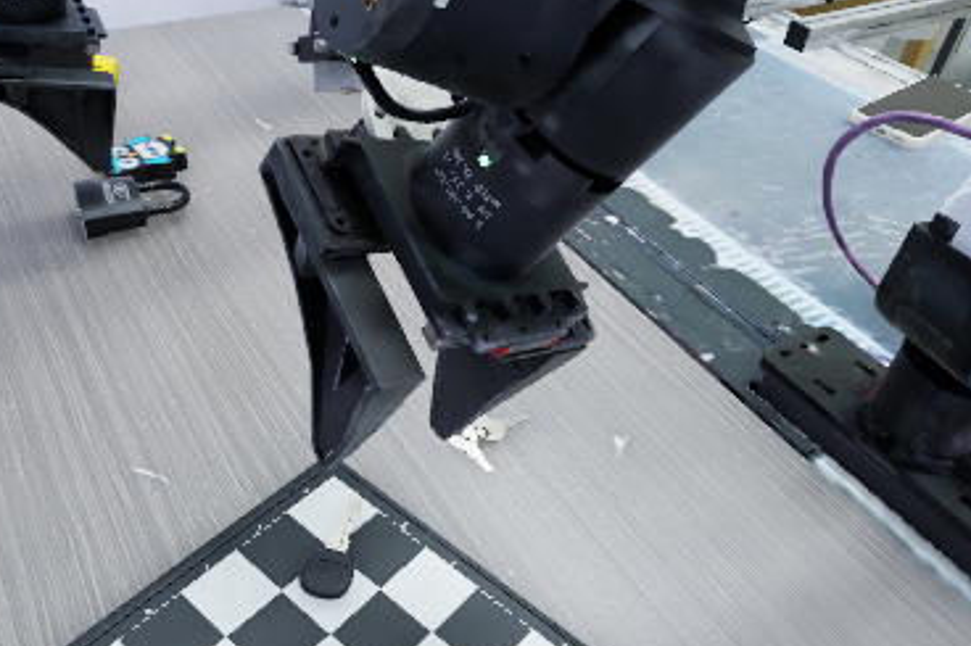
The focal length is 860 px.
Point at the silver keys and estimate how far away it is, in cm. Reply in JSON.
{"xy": [486, 433], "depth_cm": 54.7}
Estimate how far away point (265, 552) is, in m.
0.452
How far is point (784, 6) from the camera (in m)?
1.142
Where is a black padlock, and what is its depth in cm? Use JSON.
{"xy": [101, 196], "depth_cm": 68.1}
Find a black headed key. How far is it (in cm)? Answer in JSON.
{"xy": [325, 568], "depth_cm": 44.1}
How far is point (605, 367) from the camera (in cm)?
60.6
